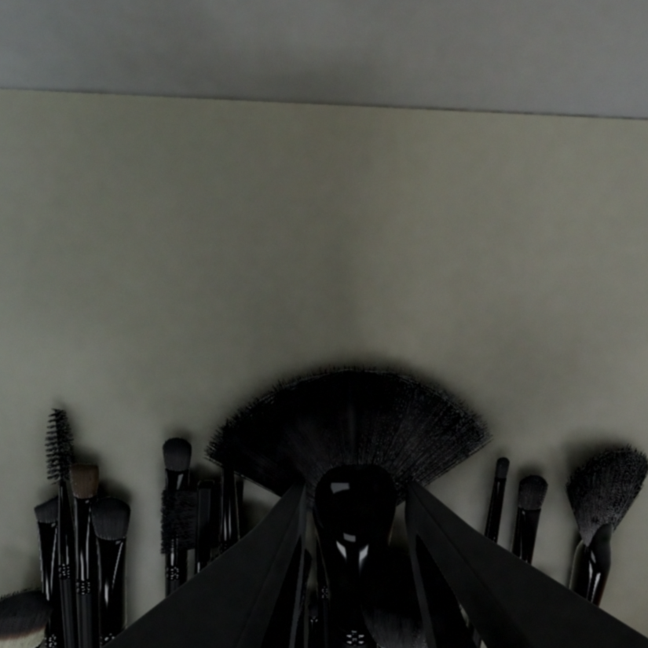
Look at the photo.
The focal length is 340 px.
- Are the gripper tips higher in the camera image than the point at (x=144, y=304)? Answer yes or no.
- no
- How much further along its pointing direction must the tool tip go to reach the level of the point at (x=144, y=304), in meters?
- approx. 0.013 m
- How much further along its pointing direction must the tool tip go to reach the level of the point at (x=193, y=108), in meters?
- approx. 0.018 m
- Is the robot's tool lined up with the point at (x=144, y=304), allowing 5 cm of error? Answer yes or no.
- no
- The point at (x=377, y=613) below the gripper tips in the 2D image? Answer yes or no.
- yes
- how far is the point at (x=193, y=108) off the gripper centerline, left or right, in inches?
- left: 1.8 in
